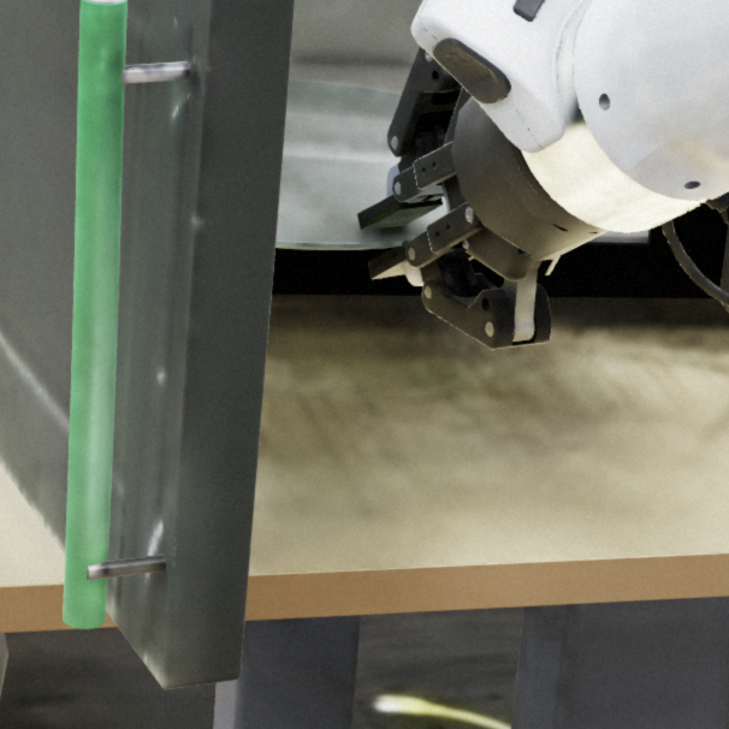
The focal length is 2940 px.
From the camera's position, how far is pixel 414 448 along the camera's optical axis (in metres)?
1.180

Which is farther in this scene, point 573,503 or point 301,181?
point 301,181

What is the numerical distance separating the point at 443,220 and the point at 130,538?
0.901 feet

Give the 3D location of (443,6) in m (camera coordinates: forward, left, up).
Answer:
(1.060, -0.028, 0.129)

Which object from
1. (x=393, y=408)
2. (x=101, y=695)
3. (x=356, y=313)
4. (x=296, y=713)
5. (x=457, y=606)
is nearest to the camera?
(x=457, y=606)

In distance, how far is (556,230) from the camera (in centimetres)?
112.0

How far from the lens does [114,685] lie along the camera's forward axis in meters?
2.747

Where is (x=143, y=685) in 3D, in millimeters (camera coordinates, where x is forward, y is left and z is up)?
(2750, 207, -300)

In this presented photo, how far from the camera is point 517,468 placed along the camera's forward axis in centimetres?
116.9

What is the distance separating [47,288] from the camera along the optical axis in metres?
1.025

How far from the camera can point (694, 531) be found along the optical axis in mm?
1126

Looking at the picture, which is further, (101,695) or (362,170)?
(101,695)

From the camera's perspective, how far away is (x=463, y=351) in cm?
128.0

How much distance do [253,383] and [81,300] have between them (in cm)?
6.2

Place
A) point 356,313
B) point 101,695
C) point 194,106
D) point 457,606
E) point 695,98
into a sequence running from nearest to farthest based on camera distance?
point 194,106 → point 695,98 → point 457,606 → point 356,313 → point 101,695

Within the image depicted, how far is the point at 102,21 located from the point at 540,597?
1.113 feet

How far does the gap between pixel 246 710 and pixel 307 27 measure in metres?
0.550

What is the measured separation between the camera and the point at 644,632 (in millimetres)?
1254

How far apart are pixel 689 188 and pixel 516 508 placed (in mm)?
156

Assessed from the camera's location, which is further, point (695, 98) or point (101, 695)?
point (101, 695)

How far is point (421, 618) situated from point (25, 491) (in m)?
1.865

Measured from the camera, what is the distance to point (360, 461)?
1.164 m

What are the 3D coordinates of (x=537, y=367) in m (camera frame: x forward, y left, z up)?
(1.270, -0.075, -0.001)
